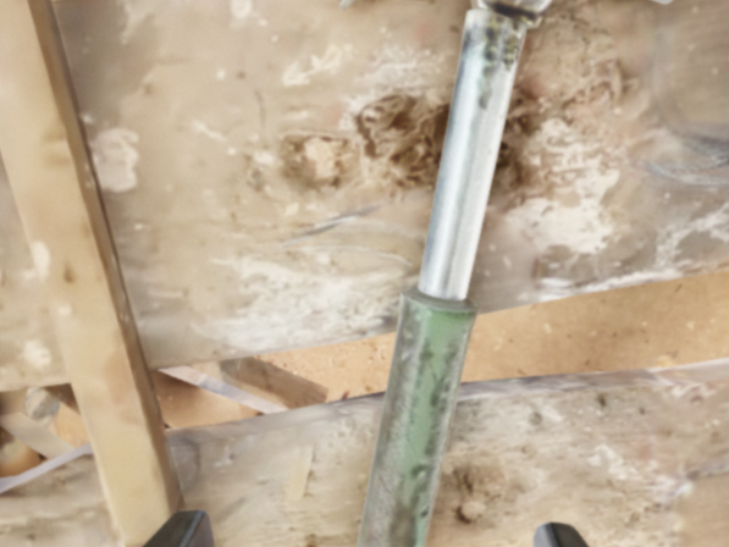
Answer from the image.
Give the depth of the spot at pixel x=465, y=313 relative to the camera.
about 229 mm
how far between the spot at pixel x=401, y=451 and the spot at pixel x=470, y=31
about 154 mm
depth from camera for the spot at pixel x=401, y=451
about 242 mm
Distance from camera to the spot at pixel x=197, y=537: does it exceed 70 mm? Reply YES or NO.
YES
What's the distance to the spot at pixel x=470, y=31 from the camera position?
about 214 mm
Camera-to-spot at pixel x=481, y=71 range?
about 213 mm
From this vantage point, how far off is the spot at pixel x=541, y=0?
about 206 mm
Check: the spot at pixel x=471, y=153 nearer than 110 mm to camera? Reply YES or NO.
NO
